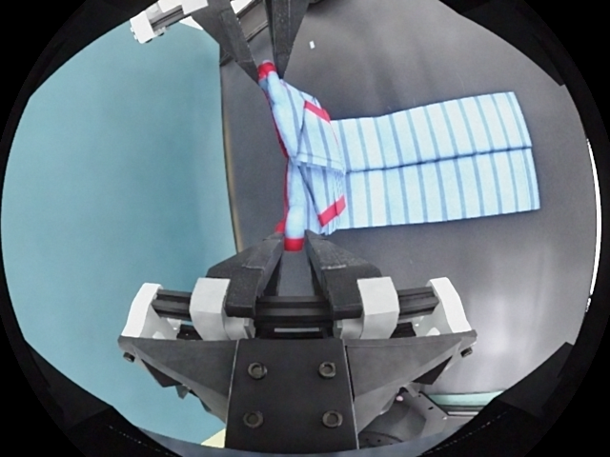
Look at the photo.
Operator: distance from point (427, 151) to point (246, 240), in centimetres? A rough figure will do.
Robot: 40 cm or so.
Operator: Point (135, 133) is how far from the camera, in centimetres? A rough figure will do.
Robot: Roughly 33 cm.
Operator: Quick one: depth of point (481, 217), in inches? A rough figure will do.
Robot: 9 in from the camera.
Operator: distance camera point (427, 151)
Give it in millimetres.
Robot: About 242 mm from the camera.
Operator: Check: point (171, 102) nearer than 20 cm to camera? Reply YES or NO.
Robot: NO.
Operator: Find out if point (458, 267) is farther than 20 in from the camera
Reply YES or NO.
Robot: NO.
